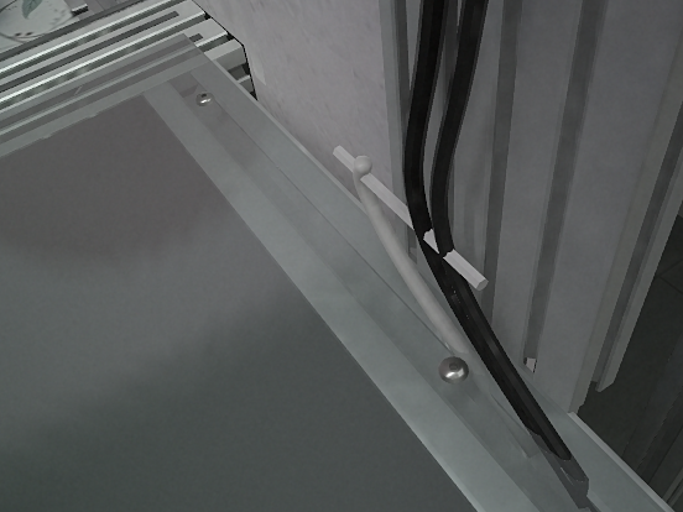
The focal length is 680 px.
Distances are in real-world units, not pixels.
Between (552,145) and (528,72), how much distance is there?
1.7 cm

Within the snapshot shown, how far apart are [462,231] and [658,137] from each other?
8.4 cm

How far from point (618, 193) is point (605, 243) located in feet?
0.049

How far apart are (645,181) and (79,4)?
0.415m

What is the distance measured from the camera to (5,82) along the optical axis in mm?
370

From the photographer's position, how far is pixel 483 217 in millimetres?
192

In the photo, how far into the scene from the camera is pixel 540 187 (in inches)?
6.37

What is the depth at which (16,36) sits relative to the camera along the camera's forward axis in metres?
0.404

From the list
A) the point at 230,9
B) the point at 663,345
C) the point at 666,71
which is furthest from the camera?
the point at 663,345

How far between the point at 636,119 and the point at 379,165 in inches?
6.64

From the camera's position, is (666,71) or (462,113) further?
(462,113)

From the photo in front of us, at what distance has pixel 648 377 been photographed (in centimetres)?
104.4

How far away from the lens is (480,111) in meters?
0.167

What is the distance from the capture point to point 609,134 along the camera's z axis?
0.134 metres

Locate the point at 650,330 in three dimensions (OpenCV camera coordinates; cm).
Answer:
(49.1, 11.9, 109.6)

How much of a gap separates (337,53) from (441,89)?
0.104 m

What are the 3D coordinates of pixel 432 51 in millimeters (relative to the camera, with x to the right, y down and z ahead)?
(20, -45, 151)

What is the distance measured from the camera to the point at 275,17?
30.7cm

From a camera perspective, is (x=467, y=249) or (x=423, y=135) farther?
(x=467, y=249)

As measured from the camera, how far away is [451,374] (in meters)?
0.215

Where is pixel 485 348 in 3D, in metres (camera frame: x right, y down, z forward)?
(0.043, 0.027, 0.202)

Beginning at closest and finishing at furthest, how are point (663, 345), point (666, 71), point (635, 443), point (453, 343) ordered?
point (666, 71)
point (453, 343)
point (635, 443)
point (663, 345)

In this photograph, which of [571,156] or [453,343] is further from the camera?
[453,343]
